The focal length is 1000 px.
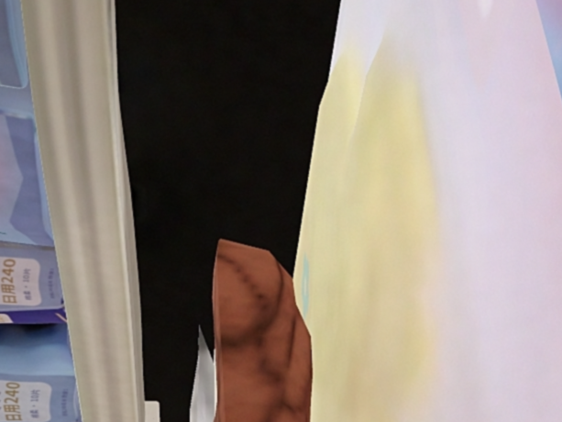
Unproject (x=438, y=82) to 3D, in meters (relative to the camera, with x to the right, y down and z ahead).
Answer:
(0.024, -0.020, 0.155)

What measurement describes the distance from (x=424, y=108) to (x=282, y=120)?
0.987 metres

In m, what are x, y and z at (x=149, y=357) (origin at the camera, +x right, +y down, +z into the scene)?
(-0.197, 0.220, 1.500)

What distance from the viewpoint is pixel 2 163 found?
64.7 centimetres

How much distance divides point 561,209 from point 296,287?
216 mm

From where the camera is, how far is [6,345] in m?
0.839

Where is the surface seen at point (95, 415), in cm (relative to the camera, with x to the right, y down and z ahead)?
(-15.6, 17.1, 83.5)

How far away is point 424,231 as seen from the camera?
15.6 centimetres

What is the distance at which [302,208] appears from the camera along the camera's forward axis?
4.137 ft

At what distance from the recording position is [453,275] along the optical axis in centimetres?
14.3

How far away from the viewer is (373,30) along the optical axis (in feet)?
0.711

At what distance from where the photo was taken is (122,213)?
0.654 m

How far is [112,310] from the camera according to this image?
72.9 cm

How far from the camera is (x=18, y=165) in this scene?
64.8 cm
